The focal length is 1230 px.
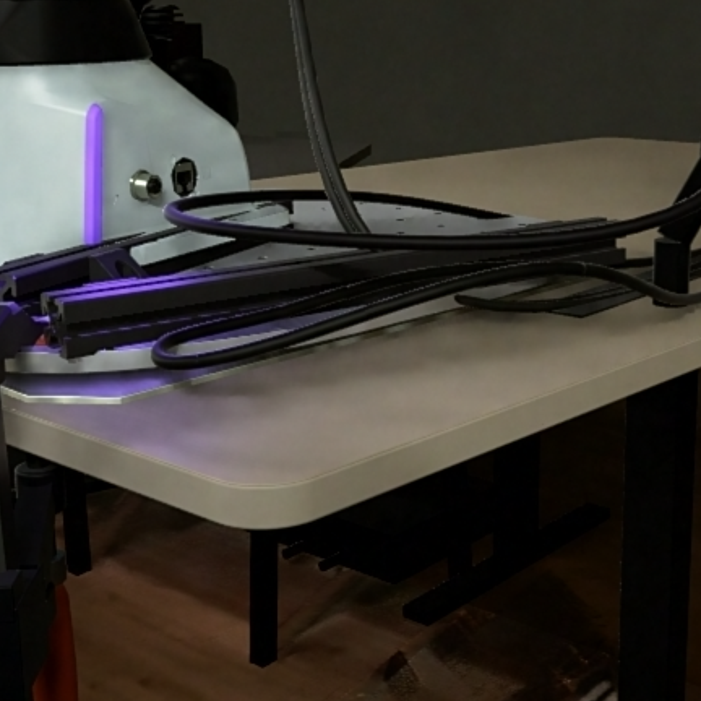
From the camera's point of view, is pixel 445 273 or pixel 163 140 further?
pixel 163 140

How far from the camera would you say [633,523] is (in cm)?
159.6

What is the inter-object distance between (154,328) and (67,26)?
19.6cm

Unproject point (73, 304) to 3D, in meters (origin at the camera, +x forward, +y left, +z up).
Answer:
(0.532, 0.117, 0.020)

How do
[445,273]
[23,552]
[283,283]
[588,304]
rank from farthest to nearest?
[588,304], [445,273], [283,283], [23,552]

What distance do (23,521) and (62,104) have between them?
225 mm

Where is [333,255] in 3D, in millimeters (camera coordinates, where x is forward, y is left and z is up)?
(622, 8, 48)

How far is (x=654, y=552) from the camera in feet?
5.183

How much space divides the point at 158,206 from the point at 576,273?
27.6 cm

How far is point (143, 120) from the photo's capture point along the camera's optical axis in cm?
69.0

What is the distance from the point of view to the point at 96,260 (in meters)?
0.631

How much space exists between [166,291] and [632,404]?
1.102 m

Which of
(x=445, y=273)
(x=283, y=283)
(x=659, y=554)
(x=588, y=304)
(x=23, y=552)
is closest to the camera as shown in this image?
(x=23, y=552)

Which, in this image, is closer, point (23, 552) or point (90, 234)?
point (23, 552)

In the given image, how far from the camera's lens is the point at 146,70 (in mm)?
704

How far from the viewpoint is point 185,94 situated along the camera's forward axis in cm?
73.2

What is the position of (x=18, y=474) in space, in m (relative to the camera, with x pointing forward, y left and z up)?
(0.579, 0.150, -0.056)

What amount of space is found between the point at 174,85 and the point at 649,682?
1191 millimetres

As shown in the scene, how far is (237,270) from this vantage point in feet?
1.939

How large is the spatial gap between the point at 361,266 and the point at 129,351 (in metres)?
0.128

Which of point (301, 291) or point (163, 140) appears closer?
point (301, 291)

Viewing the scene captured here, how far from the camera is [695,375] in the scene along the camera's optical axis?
1527mm

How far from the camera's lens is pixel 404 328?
0.659m
